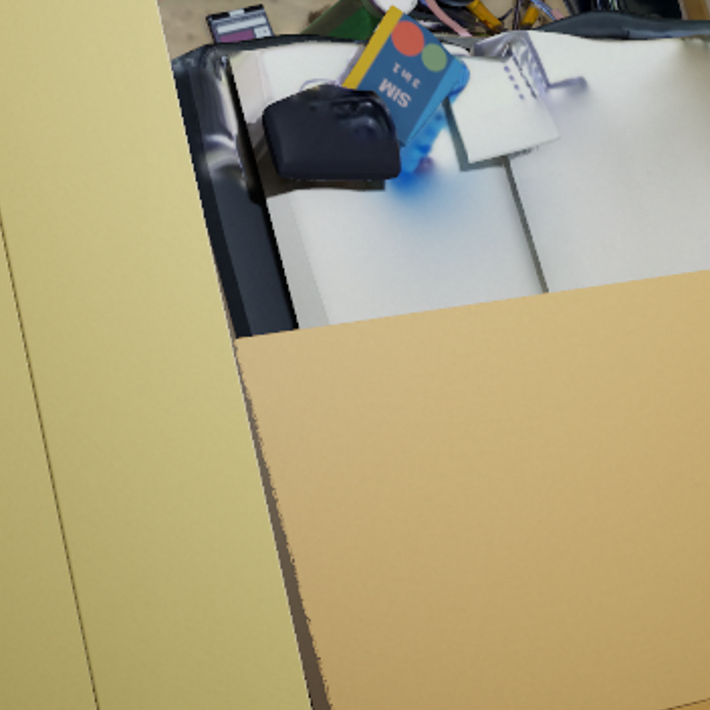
(1) Depth ordering question: the colorful card seen at (416, 61) in front of the spot at (212, 374) relative to the camera? (Y/N)
Solution: N
(2) Is the small black box seen at (329, 142) less than 11 feet from the camera? (Y/N)
Solution: Y
(3) In terms of depth, which comes first from the camera: the spot at (686, 414) or the spot at (63, 606)?
Solution: the spot at (63, 606)
(4) Please determine how far apart the colorful card seen at (416, 61) and the spot at (444, 376) are. No need to be exact. Write numbers in words.
Solution: one foot
(5) Please give distance of the small black box seen at (329, 142) from the spot at (152, 9). No need to be exact. Write numbers in words.
Solution: one foot
